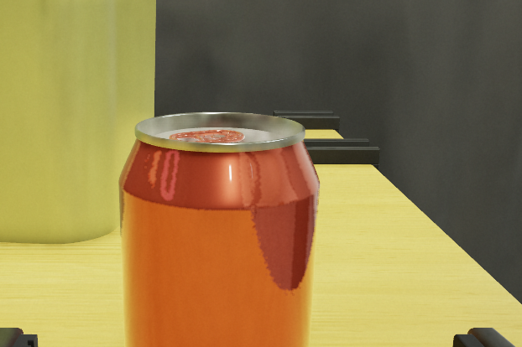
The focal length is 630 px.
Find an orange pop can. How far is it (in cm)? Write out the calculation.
Location: (218, 288)
Endpoints: (120, 257), (315, 257)
Size in pixels = 315 − 120 = 195 px
True size ≈ 6.0 cm
Distance from the camera = focal length × true size ÷ size in pixels = 630 × 6.0 ÷ 195 = 19.4 cm
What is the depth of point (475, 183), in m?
1.545
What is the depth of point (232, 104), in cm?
130.9
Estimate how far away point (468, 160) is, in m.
1.529
